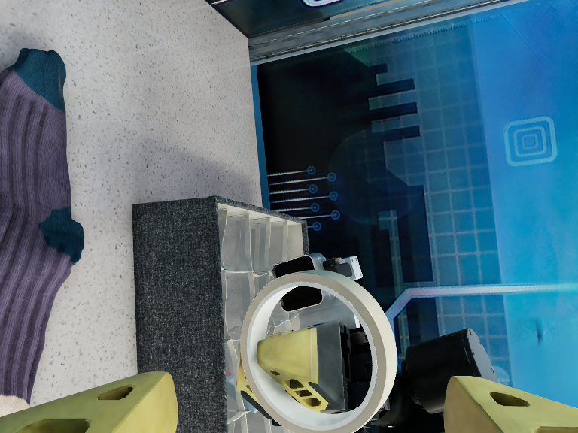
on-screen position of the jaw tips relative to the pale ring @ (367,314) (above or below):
below
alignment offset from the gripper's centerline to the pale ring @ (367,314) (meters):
0.03 right, 0.07 down
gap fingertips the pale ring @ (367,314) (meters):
0.15
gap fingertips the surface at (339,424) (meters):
0.17
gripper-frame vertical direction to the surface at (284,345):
down
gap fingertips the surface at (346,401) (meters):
0.23
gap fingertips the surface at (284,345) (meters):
0.19
